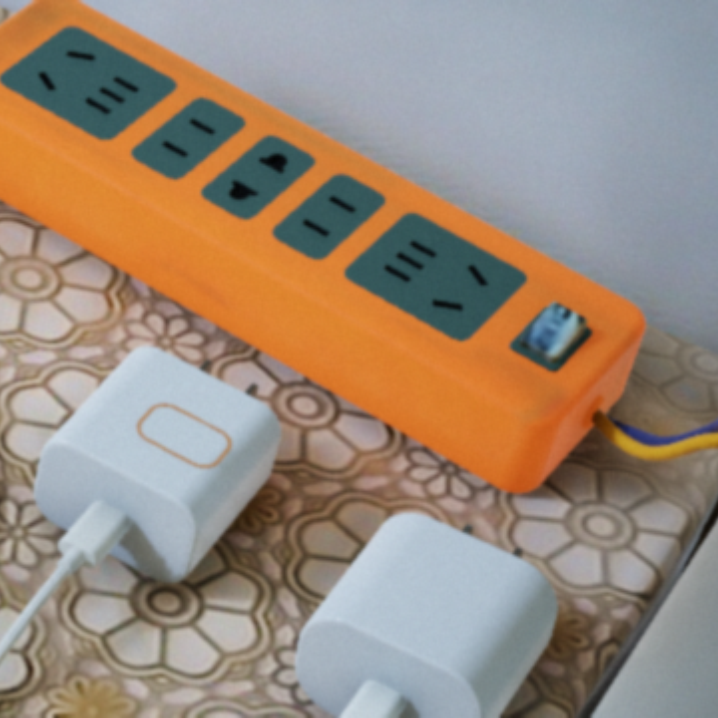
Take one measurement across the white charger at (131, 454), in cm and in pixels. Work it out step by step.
Real size ≈ 4.3 cm
Edge pixels: (77, 409), (223, 530)
Size in pixels = sqrt((223 - 77)^2 + (530 - 409)^2) = 190 px
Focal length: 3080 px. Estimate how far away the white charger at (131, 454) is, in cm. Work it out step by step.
Depth = focal length * real size / size in pixels = 3080 * 4.3 / 190 = 69.7 cm
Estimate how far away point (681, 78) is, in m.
0.787
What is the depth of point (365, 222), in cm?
77.2
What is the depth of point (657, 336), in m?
0.805
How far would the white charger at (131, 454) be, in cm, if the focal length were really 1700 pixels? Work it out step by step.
Depth = focal length * real size / size in pixels = 1700 * 4.3 / 190 = 38.5 cm
